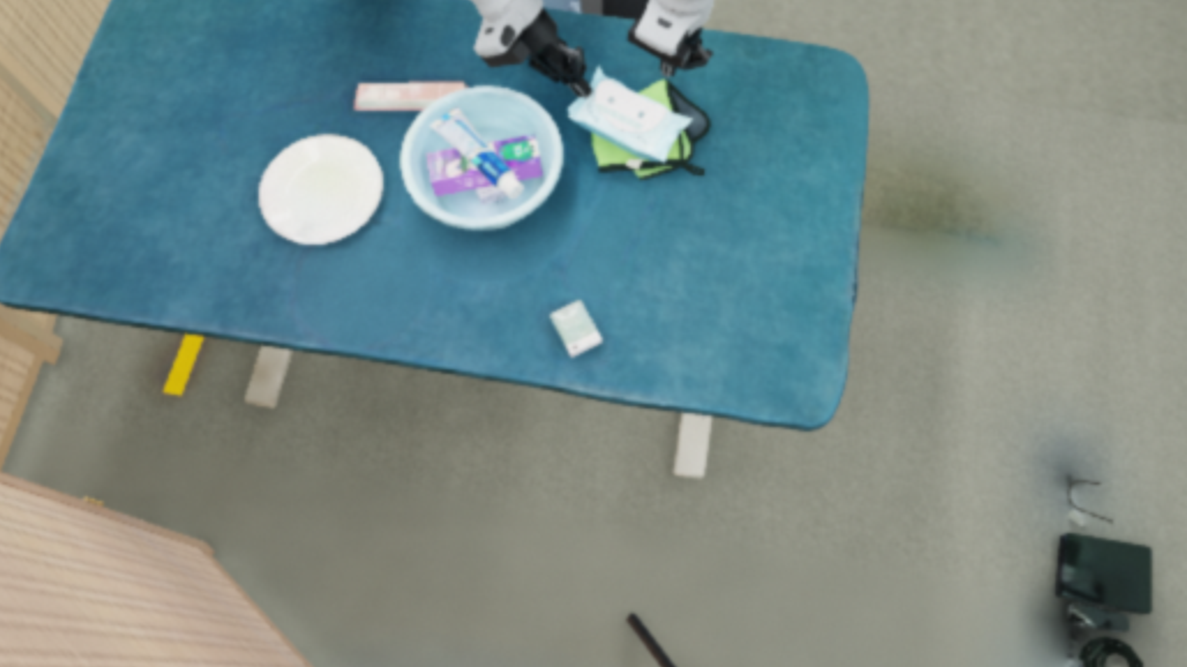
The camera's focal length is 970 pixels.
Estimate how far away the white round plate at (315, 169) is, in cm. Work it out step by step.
True size ≈ 20.5 cm
Opposite edges: (277, 232), (364, 145)
Size in pixels = sqrt((364 - 277)^2 + (232 - 145)^2) = 123 px
Distance = focal length * true size / size in pixels = 970 * 20.5 / 123 = 161.7 cm
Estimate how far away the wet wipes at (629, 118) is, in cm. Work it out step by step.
True size ≈ 15.9 cm
Opposite edges: (590, 97), (673, 143)
Size in pixels = sqrt((673 - 590)^2 + (143 - 97)^2) = 95 px
Distance = focal length * true size / size in pixels = 970 * 15.9 / 95 = 162.3 cm
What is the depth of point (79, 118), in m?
1.691
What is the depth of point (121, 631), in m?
1.315
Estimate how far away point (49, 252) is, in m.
1.591
